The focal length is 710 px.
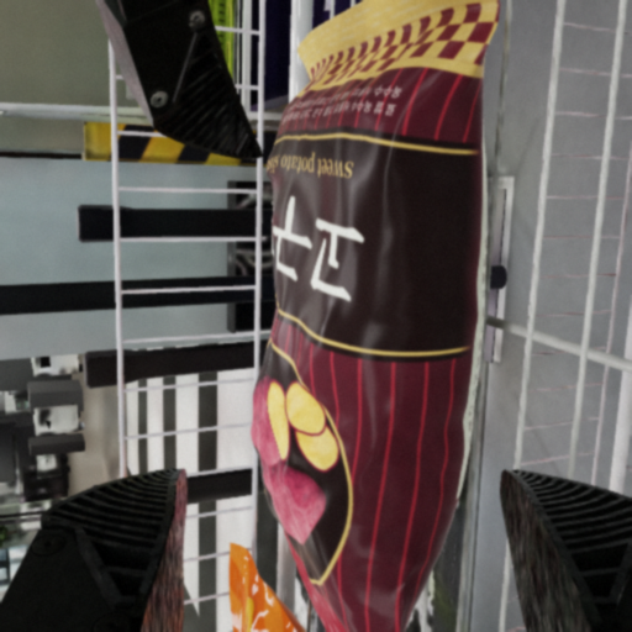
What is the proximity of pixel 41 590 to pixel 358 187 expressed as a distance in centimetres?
12.8

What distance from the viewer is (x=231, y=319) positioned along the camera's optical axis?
2.13m

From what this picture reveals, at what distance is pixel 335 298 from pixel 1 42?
1766 mm

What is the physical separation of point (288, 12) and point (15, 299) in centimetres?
111.6

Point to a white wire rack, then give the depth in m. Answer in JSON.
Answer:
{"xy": [580, 351], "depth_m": 0.205}

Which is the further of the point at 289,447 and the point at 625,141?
the point at 625,141

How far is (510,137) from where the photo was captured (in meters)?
1.50

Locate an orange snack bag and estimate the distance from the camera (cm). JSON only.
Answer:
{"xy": [249, 586], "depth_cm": 38.4}

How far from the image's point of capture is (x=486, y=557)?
1656mm

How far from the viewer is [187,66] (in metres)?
0.20

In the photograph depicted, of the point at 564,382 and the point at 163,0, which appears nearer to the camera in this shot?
the point at 163,0

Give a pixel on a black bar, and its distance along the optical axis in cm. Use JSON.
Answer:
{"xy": [215, 362], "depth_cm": 161.4}

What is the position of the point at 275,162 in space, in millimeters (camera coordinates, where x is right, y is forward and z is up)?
(-15, 262, 57)

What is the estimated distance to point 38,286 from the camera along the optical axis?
1.17 m

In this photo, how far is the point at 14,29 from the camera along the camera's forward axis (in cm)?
168.3

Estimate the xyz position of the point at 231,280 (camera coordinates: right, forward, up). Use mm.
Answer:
(-154, 1292, 64)

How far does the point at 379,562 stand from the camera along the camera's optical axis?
0.21 meters

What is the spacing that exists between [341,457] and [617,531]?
97 mm

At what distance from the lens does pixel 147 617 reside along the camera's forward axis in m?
0.11

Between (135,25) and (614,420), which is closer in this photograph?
(135,25)
